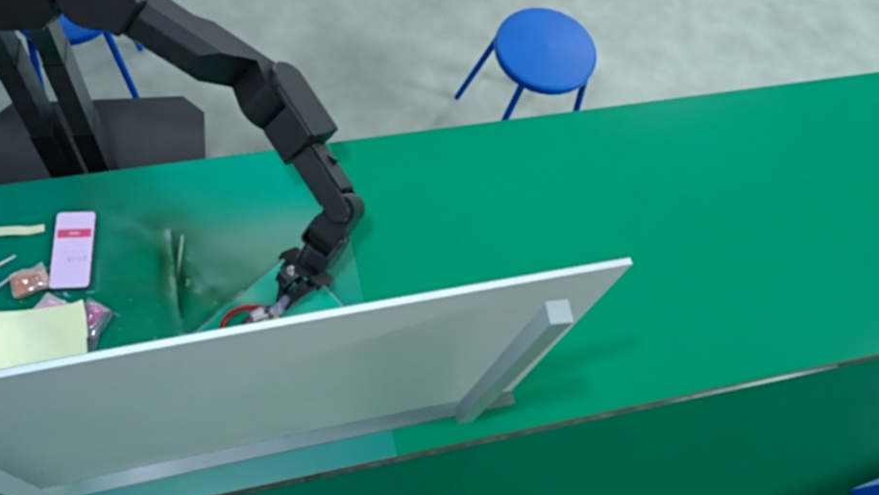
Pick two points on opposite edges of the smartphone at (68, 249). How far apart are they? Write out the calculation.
Actual span ≈ 8.1 cm
Edges: (52, 248), (94, 252)
Apparent span = sqrt((94 - 52)^2 + (252 - 248)^2) = 42 px
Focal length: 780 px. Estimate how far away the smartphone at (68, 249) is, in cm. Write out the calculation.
Distance = focal length * actual span / apparent span = 780 * 8.1 / 42 = 150.4 cm
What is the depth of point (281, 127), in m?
1.45
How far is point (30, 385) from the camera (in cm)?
87.9
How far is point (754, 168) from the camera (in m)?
1.83
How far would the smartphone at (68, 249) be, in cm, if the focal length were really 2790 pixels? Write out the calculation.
Distance = focal length * actual span / apparent span = 2790 * 8.1 / 42 = 538.1 cm
